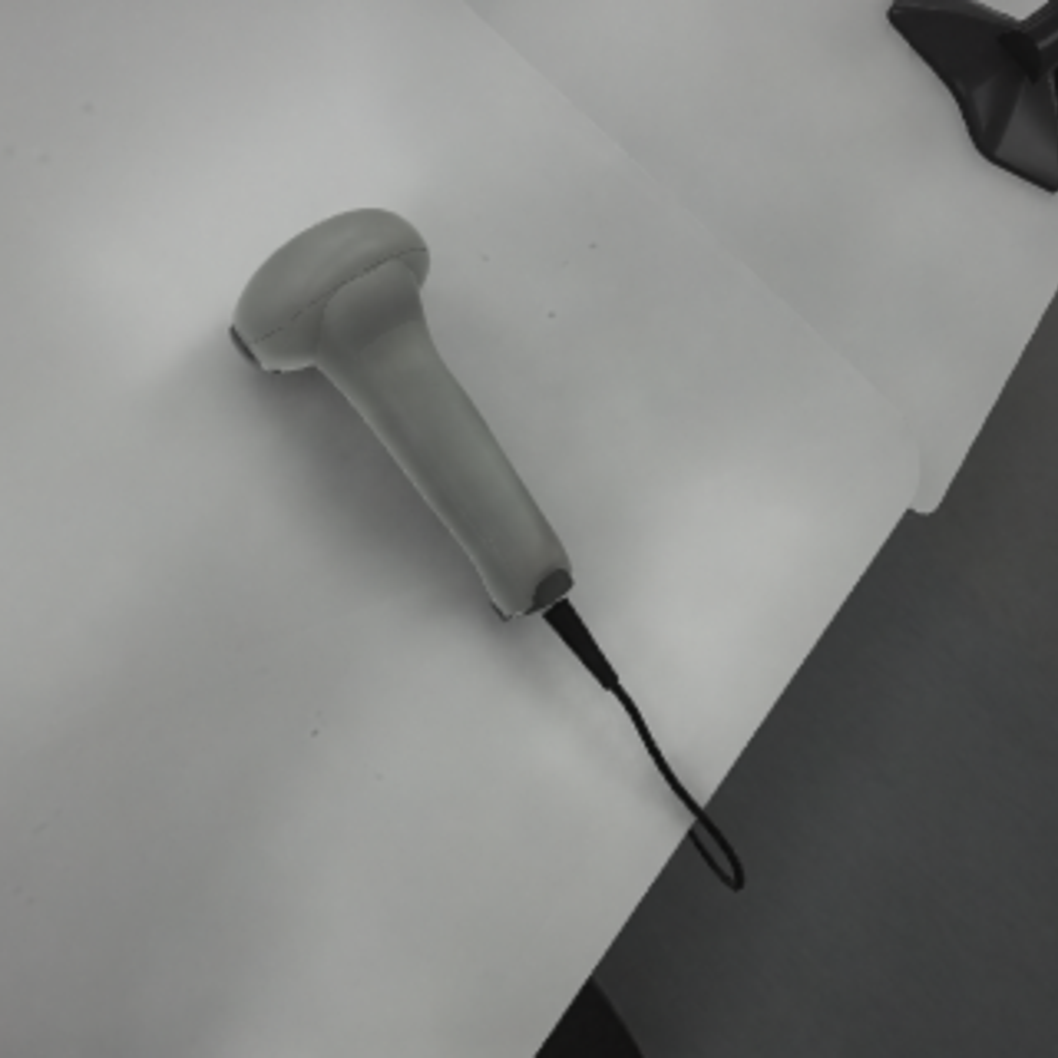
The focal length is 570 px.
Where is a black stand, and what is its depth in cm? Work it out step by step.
Position in the image: (957, 41)
Edge pixels: (1001, 13), (1001, 168)
Apparent span = 168 − 13 = 155 px
True span ≈ 10.5 cm
Depth = focal length × true span / apparent span = 570 × 10.5 / 155 = 38.6 cm
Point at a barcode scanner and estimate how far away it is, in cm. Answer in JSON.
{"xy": [365, 319], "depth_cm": 16.3}
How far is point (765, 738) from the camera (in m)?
1.035
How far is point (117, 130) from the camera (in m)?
0.241
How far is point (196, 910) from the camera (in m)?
0.190
